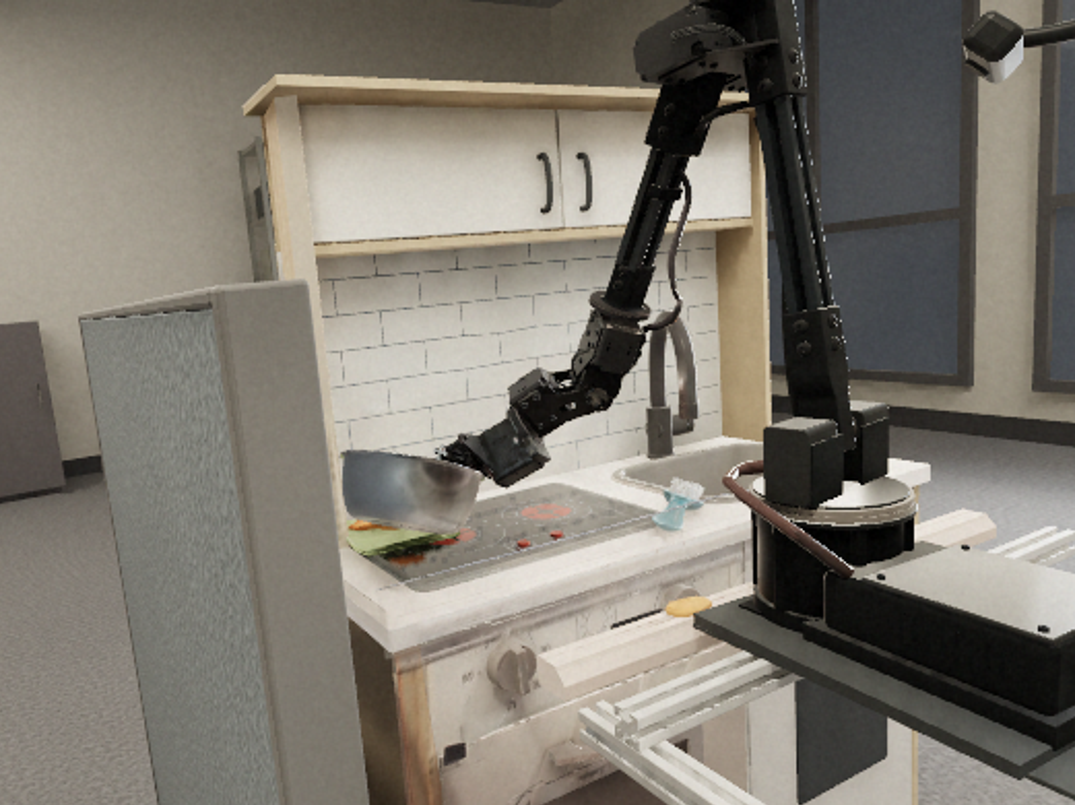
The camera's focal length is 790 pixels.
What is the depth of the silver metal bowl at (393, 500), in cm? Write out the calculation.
Actual size ≈ 10.6 cm
Edges: (342, 481), (474, 503)
Size in pixels = √((474 − 342)² + (503 − 481)²) = 134 px
Depth = focal length × actual size / size in pixels = 790 × 10.6 / 134 = 62.5 cm
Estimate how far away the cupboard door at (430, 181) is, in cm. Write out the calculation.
Actual size ≈ 12.6 cm
Edges: (426, 107), (434, 237)
Size in pixels = √((434 − 426)² + (237 − 107)²) = 130 px
Depth = focal length × actual size / size in pixels = 790 × 12.6 / 130 = 76.6 cm
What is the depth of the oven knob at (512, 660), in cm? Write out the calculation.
Actual size ≈ 4.1 cm
Edges: (503, 691), (519, 639)
Size in pixels = √((519 − 503)² + (691 − 639)²) = 54 px
Depth = focal length × actual size / size in pixels = 790 × 4.1 / 54 = 60.0 cm
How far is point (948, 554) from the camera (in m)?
0.46
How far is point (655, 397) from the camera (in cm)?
99.7
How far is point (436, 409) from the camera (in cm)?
88.9
